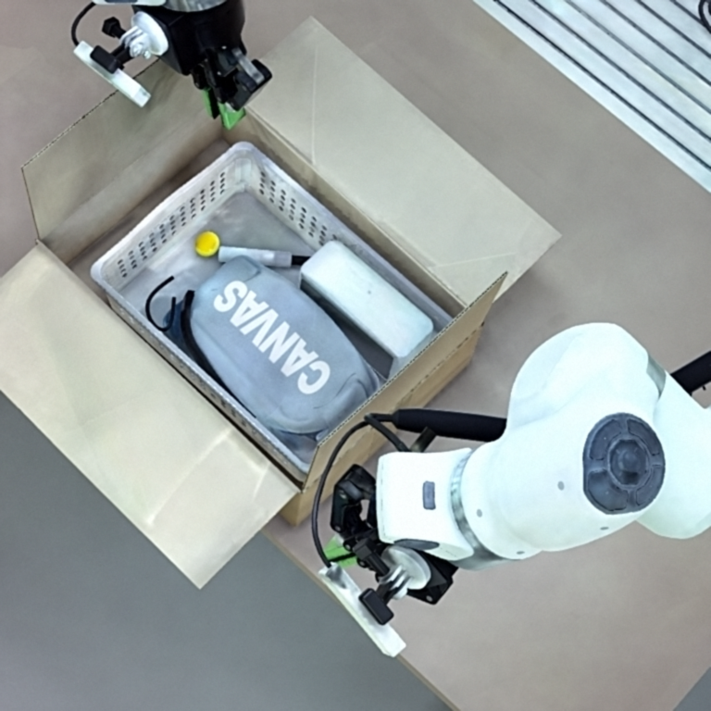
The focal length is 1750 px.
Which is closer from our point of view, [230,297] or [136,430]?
[136,430]

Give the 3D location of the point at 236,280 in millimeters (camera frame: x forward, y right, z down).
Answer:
(1684, -115, -72)

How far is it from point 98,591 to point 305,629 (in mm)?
303

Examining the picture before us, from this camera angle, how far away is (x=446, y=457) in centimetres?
127.1

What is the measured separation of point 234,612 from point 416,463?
131.8cm

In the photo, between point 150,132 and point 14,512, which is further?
point 14,512

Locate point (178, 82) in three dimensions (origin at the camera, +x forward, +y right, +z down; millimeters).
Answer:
(1639, -166, -255)

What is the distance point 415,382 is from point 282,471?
16.5cm

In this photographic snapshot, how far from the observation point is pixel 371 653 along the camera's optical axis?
2522 millimetres

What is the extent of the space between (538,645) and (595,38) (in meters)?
0.798

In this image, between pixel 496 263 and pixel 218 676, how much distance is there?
41.18 inches

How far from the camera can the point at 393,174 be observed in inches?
66.47

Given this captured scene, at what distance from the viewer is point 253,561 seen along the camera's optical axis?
8.404 ft

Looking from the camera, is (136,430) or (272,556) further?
(272,556)

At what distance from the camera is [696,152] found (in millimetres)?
2025

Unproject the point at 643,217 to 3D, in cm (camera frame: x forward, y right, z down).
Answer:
(181.3, 29.9, -14.3)

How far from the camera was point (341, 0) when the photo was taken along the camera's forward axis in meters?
1.889

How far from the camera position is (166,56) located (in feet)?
4.911

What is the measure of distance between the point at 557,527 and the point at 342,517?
24.9cm

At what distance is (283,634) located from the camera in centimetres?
252.2

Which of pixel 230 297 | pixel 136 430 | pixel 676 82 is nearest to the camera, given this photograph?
pixel 136 430

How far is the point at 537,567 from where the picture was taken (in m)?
1.650

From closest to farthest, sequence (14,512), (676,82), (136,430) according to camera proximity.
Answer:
(136,430), (676,82), (14,512)
